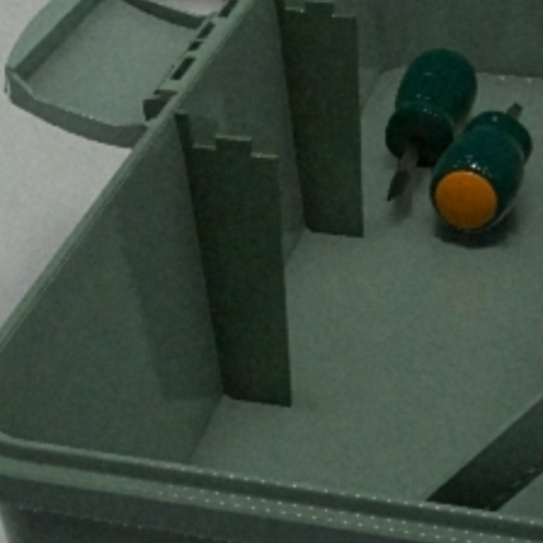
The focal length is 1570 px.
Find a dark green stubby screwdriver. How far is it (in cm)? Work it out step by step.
Position in the image: (478, 168)
Opposite edges: (453, 141), (518, 190)
Apparent size = sqrt((518 - 453)^2 + (190 - 141)^2) = 81 px
Physical size ≈ 3.0 cm
Depth = focal length * physical size / apparent size = 1570 * 3.0 / 81 = 58.1 cm
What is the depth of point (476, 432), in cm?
49.0
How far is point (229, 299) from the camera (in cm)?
48.9
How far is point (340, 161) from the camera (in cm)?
58.1
